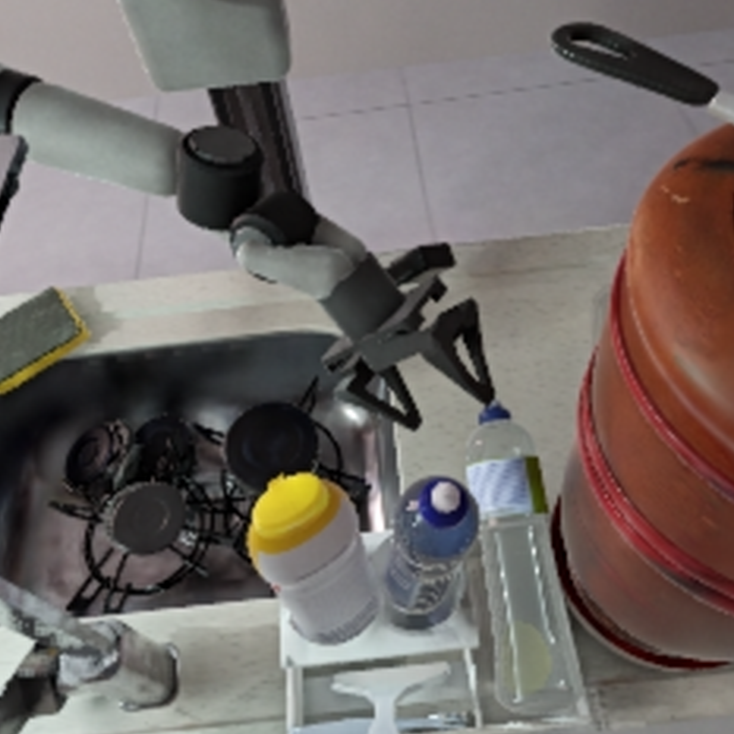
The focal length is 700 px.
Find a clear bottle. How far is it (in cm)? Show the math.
Location: (511, 486)
Opposite edges: (487, 422), (544, 711)
Apparent span = sqrt((544 - 487)^2 + (711 - 422)^2) = 295 px
Physical span ≈ 21.2 cm
Depth = focal length * physical span / apparent span = 700 * 21.2 / 295 = 50.3 cm
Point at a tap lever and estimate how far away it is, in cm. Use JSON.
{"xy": [1, 729], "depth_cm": 48.6}
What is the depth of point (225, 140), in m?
0.515
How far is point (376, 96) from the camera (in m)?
2.272
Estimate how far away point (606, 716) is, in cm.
54.2
